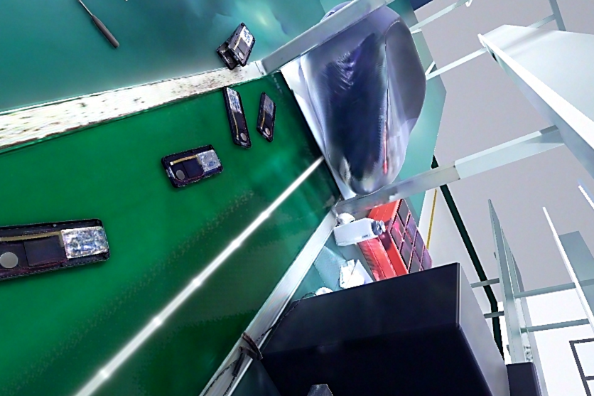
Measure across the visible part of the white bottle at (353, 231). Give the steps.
True span ≈ 10.2 cm
Endpoints: (335, 237), (371, 227)
Span in pixels = sqrt((371 - 335)^2 + (237 - 227)^2) = 37 px
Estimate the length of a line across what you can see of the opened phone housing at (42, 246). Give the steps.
True span ≈ 5.5 cm
Endpoints: (38, 223), (47, 271)
Span in pixels = sqrt((47 - 38)^2 + (271 - 223)^2) = 49 px
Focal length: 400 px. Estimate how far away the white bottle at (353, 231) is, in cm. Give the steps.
Distance from the camera = focal length * true span / span in pixels = 400 * 10.2 / 37 = 110.3 cm
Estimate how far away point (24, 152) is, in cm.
46.8
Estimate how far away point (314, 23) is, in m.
1.525
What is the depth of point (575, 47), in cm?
148.8
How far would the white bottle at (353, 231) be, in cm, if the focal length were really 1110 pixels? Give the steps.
Distance from the camera = focal length * true span / span in pixels = 1110 * 10.2 / 37 = 306.0 cm
